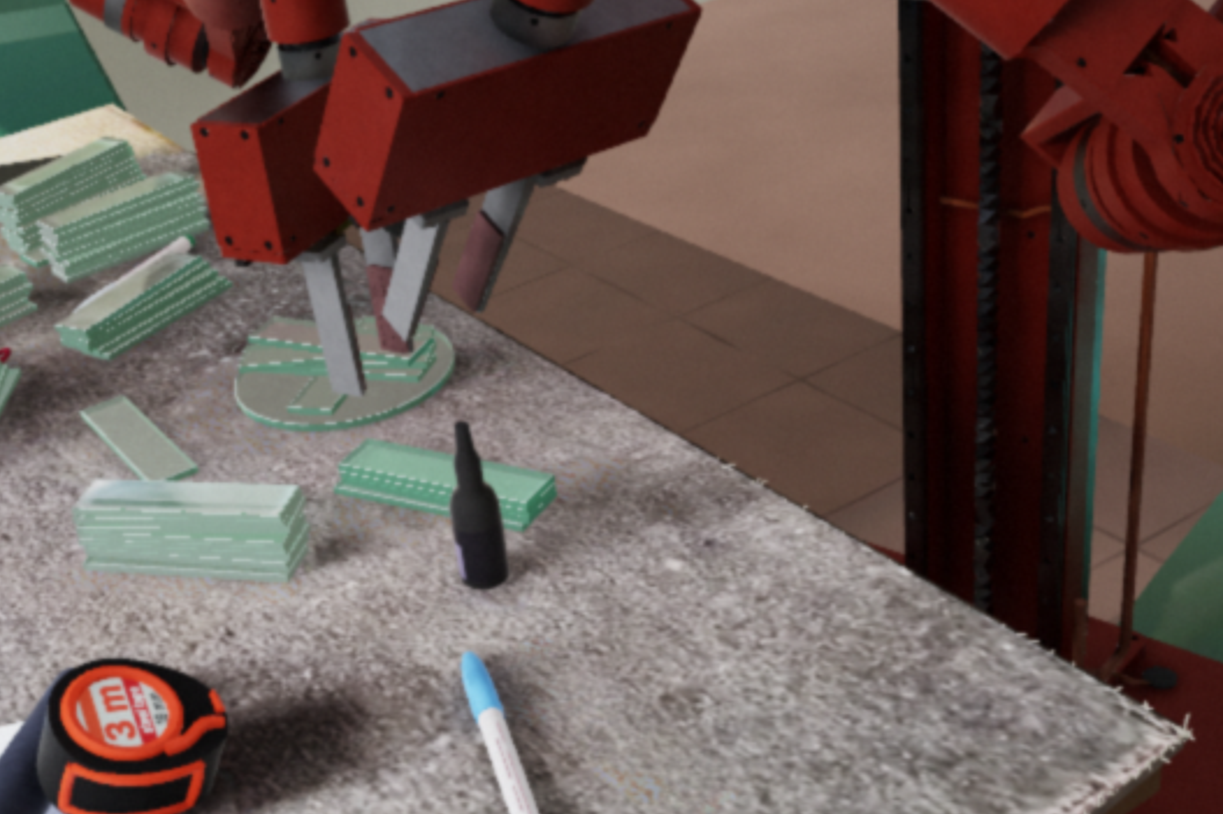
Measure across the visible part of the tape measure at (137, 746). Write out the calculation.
Actual span ~ 7.4 cm
Endpoints: (44, 728), (217, 762)
Span in pixels = sqrt((217 - 44)**2 + (762 - 728)**2) = 176 px
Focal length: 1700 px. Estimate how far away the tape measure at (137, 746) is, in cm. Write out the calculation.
Depth = focal length * actual span / span in pixels = 1700 * 7.4 / 176 = 71.5 cm
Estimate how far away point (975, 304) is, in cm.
133.3
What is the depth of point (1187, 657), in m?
1.489
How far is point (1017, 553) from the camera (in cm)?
141.3
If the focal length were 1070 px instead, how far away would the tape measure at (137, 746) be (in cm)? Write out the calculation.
Depth = focal length * actual span / span in pixels = 1070 * 7.4 / 176 = 45.0 cm
